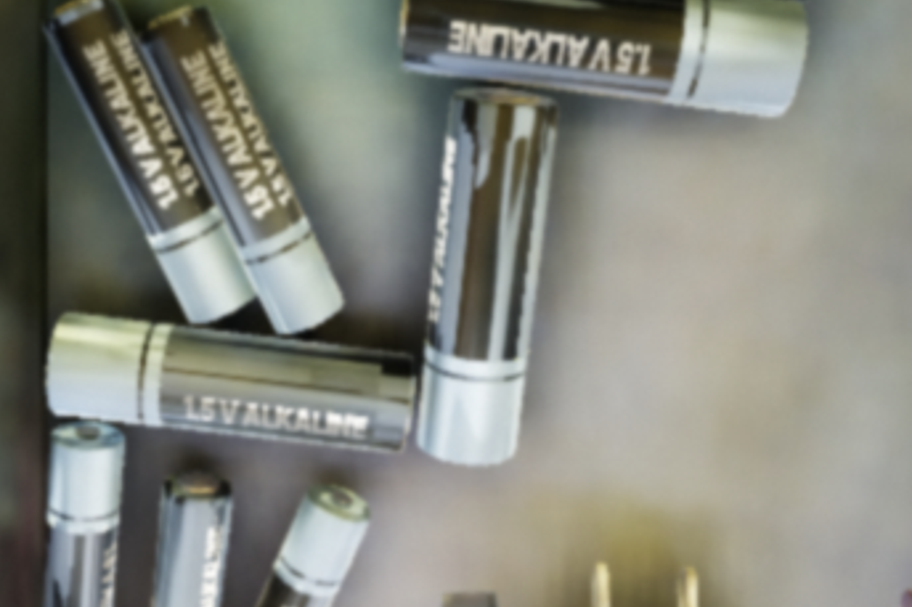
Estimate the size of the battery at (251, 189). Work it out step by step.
Physical size ~ 4.4 cm
Edge pixels: (168, 13), (315, 325)
Apparent size = sqrt((315 - 168)**2 + (325 - 13)**2) = 345 px
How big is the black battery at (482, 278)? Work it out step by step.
Physical size ~ 5.0 cm
Edge pixels: (460, 463), (506, 90)
Apparent size = sqrt((506 - 460)**2 + (463 - 90)**2) = 376 px
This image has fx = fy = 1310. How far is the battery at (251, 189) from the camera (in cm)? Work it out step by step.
Depth = focal length * physical size / apparent size = 1310 * 4.4 / 345 = 16.7 cm
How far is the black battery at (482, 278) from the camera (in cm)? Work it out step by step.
Depth = focal length * physical size / apparent size = 1310 * 5.0 / 376 = 17.4 cm
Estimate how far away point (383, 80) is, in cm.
17.5
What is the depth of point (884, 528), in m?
0.200
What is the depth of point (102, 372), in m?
0.176
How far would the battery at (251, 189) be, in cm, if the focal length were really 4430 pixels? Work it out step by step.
Depth = focal length * physical size / apparent size = 4430 * 4.4 / 345 = 56.5 cm
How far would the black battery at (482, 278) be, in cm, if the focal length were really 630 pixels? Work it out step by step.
Depth = focal length * physical size / apparent size = 630 * 5.0 / 376 = 8.4 cm
